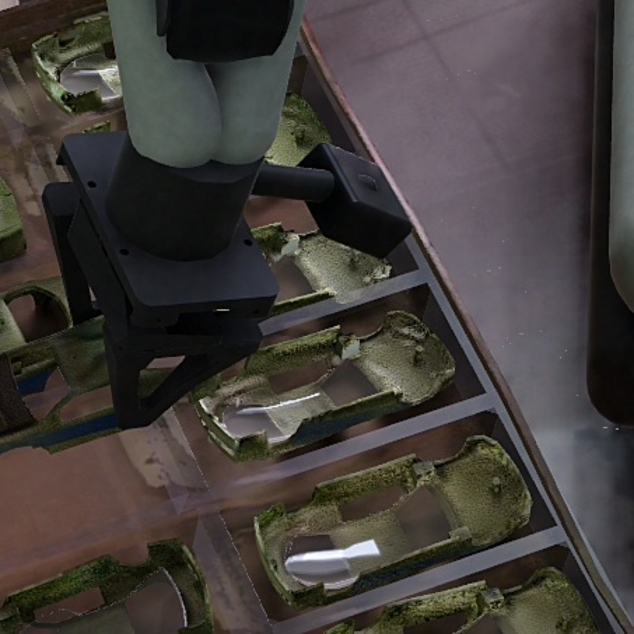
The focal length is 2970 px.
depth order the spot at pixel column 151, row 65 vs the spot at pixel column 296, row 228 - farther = spot at pixel column 296, row 228
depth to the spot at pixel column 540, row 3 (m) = 1.87
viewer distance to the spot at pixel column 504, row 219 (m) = 1.76
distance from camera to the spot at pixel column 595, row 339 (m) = 1.57
